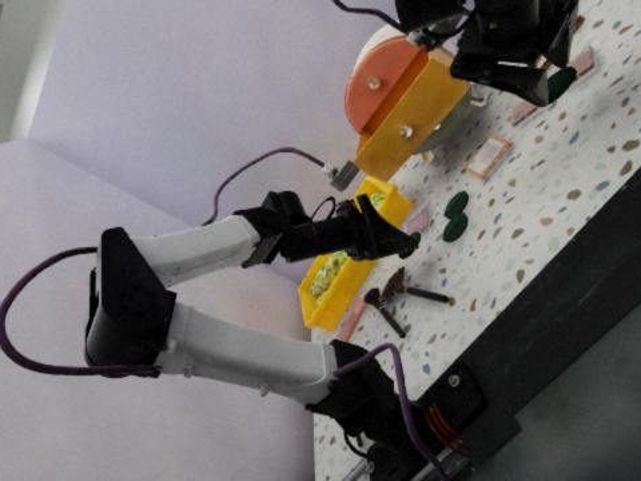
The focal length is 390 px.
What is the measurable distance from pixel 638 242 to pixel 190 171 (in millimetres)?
1034

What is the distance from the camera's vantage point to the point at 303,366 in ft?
1.413

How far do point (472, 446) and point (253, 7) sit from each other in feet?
3.386

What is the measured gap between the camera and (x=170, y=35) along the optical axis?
0.992m

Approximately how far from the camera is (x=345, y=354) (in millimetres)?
466

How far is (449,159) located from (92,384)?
0.778m

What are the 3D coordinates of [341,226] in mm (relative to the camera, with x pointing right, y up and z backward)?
(31, 22, -617)

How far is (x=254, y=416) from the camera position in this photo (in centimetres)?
74.6

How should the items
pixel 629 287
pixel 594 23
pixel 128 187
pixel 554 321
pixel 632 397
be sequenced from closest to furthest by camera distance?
1. pixel 632 397
2. pixel 629 287
3. pixel 554 321
4. pixel 594 23
5. pixel 128 187

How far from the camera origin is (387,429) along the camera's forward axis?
1.471 feet

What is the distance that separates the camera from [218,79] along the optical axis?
1.039 m

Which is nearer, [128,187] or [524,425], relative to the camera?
[524,425]

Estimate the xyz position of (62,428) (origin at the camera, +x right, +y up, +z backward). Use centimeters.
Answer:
(-37.0, -26.8, -53.1)

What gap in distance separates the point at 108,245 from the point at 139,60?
2.773ft

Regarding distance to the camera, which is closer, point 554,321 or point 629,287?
point 629,287

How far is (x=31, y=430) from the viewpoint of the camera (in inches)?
19.91

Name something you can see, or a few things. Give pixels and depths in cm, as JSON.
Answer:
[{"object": "black makeup brush", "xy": [374, 301], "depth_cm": 77.0}, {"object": "square compact", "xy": [481, 170], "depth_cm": 66.8}, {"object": "fan shaped makeup brush", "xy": [397, 289], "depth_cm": 71.0}, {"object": "yellow tray", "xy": [345, 281], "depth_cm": 88.2}]

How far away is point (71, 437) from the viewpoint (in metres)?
0.528
